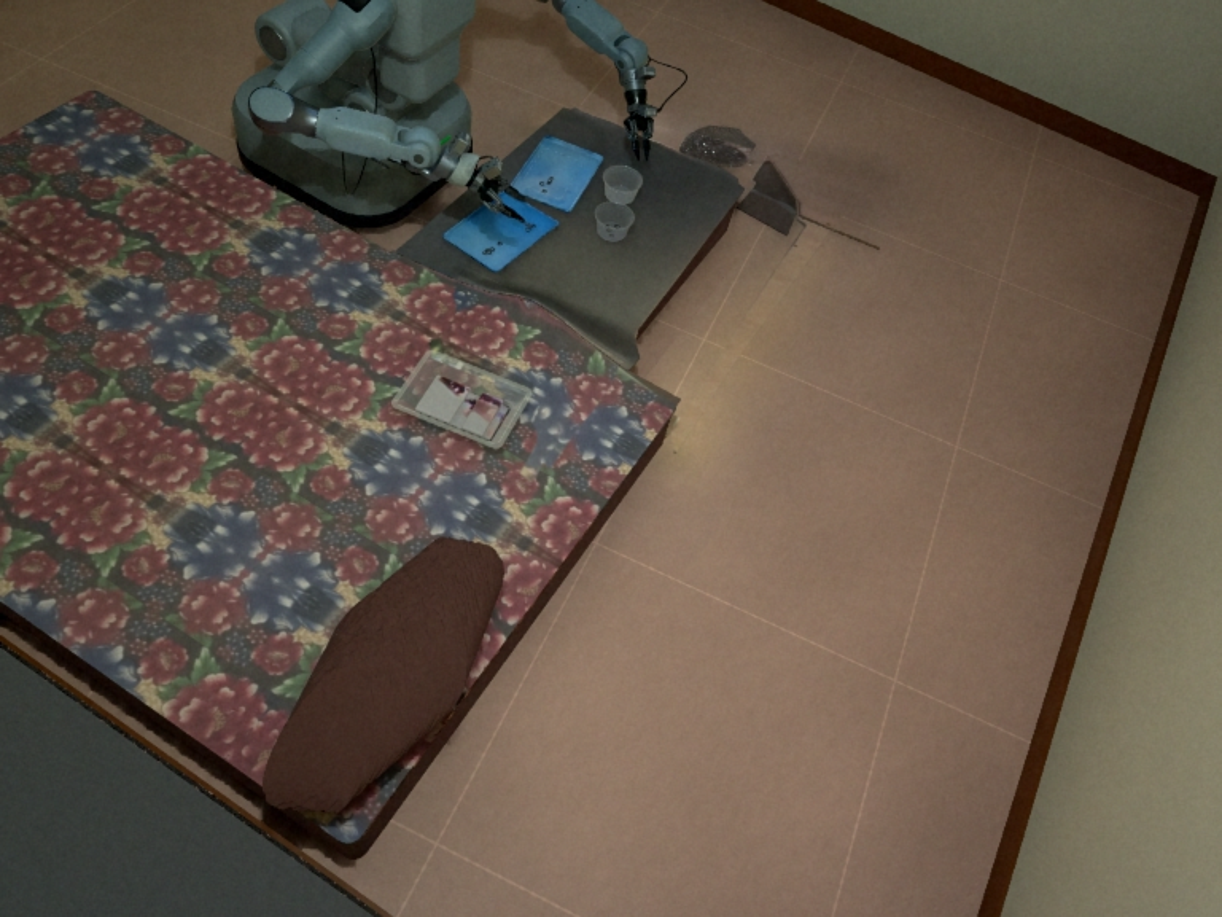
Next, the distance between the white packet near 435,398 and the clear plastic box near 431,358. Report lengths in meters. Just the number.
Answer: 0.11
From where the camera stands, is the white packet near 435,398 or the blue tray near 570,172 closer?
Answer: white packet
